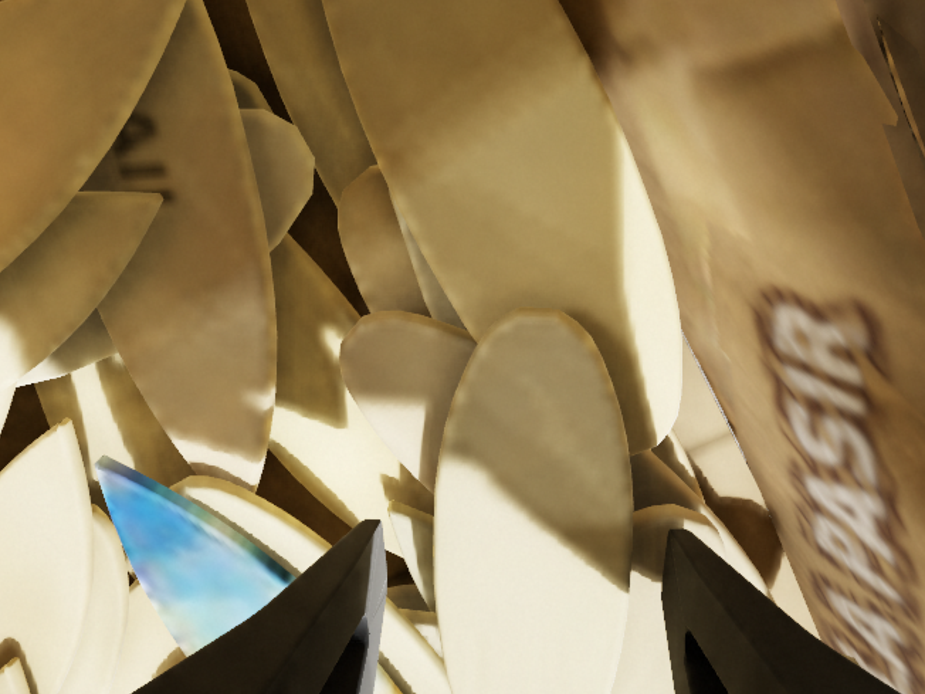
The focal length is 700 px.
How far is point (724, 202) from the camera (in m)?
0.09
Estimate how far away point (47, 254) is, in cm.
10.8
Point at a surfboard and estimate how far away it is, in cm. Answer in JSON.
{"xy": [504, 575], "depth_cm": 11.5}
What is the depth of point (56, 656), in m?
0.15
